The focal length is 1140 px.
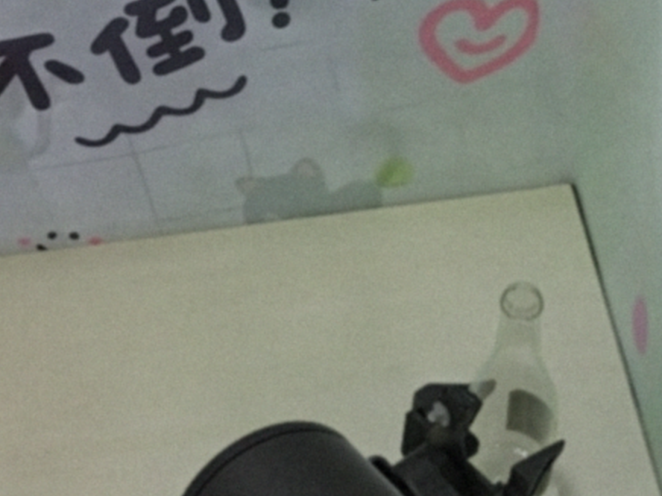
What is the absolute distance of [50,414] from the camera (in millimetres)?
1199

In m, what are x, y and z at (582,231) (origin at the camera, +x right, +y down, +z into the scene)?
(0.273, -0.018, 1.286)

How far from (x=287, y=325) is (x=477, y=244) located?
0.756 feet

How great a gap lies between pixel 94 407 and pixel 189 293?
0.556ft

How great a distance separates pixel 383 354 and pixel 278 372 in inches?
4.39

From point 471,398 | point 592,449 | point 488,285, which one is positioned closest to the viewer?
point 471,398

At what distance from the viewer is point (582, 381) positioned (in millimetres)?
1175

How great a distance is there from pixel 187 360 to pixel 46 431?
0.168m

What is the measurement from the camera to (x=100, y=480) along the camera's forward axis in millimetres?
1149

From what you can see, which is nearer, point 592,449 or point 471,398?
point 471,398

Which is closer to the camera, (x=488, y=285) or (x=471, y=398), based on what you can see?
(x=471, y=398)

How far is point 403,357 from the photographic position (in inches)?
47.55

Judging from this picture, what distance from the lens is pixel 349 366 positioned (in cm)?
120.6

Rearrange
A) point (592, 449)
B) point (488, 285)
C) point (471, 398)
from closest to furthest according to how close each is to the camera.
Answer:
point (471, 398)
point (592, 449)
point (488, 285)

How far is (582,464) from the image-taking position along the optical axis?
112.1 cm

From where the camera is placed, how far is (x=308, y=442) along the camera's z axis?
58.1 centimetres

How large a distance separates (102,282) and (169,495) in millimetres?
284

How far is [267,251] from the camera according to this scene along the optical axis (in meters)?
1.307

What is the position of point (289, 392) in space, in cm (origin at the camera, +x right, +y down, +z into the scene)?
(-4.4, 15.1, 119.3)

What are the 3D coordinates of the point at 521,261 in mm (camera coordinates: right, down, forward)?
(205, 15, 1269)

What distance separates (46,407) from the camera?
120.5 centimetres

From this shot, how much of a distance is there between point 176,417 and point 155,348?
0.092 m
